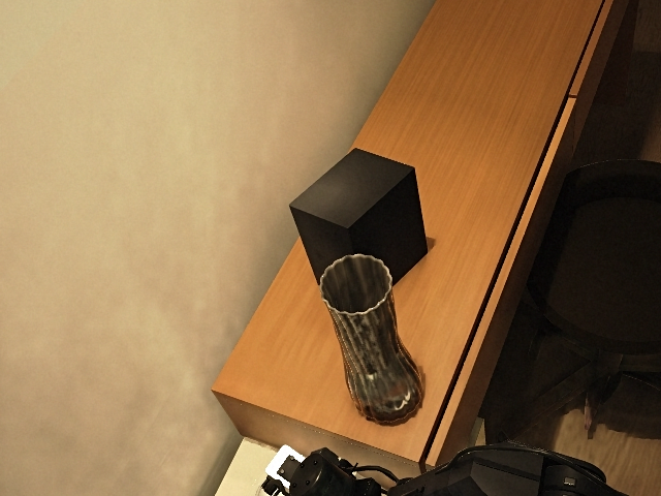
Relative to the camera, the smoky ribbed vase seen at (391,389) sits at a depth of 951 mm.
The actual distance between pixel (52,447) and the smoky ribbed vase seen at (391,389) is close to 402 mm.
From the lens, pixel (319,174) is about 1325 mm away.
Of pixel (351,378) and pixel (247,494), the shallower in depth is pixel (351,378).
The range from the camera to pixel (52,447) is 839 mm.
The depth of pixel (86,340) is 854 mm.
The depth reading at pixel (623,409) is 1693 mm.
